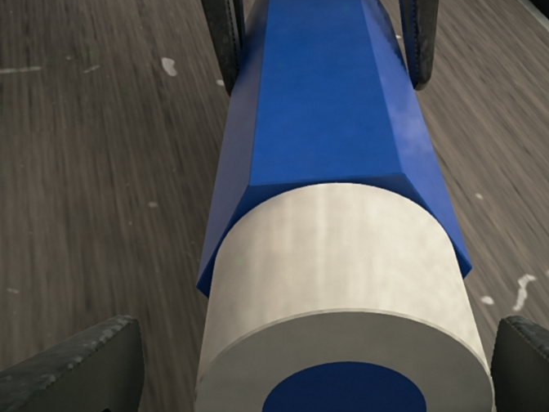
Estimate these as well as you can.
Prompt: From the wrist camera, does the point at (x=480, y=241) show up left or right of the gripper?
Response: Right.

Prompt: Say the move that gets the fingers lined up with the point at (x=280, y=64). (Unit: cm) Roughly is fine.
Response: Left by 1 cm, up by 4 cm.

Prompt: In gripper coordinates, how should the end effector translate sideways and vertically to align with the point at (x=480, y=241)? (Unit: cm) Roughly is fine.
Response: Right by 6 cm, down by 4 cm.

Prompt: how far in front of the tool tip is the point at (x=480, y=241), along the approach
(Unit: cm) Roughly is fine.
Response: 11 cm.

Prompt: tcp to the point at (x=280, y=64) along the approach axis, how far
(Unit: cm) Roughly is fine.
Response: 4 cm.

